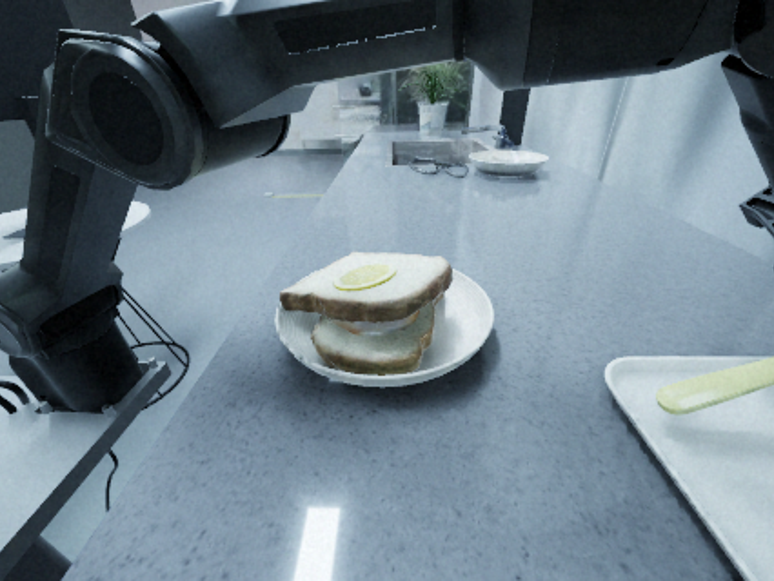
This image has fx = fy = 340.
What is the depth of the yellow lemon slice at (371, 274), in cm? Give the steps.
True size ≈ 5.6 cm
Opposite edges: (332, 285), (395, 269)
Size in pixels = √((395 − 332)² + (285 − 269)²) = 65 px
Distance = focal length × true size ÷ size in pixels = 340 × 5.6 ÷ 65 = 29.3 cm
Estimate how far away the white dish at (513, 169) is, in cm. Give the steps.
True size ≈ 16.5 cm
Opposite edges: (472, 164), (542, 164)
Size in pixels = 542 − 472 = 70 px
Distance = focal length × true size ÷ size in pixels = 340 × 16.5 ÷ 70 = 80.1 cm
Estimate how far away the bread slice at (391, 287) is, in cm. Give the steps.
True size ≈ 14.7 cm
Opposite edges: (288, 287), (448, 287)
Size in pixels = 448 − 288 = 160 px
Distance = focal length × true size ÷ size in pixels = 340 × 14.7 ÷ 160 = 31.2 cm
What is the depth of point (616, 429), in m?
0.229
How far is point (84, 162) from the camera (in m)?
0.202
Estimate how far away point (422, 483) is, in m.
0.201
